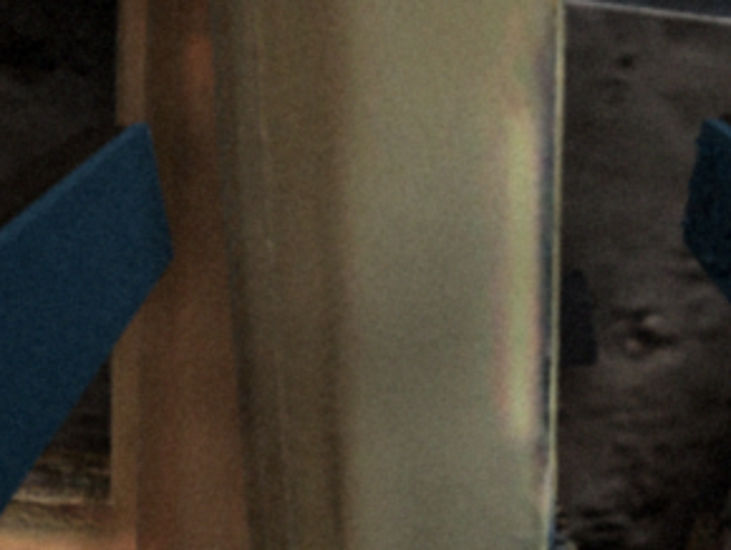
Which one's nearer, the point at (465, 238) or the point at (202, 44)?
point at (465, 238)
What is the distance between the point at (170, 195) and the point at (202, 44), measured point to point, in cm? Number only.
2.6
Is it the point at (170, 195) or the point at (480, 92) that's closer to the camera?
point at (480, 92)
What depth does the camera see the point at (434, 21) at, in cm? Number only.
8.4
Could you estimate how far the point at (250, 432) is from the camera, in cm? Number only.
10.3
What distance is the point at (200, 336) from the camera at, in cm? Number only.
12.7
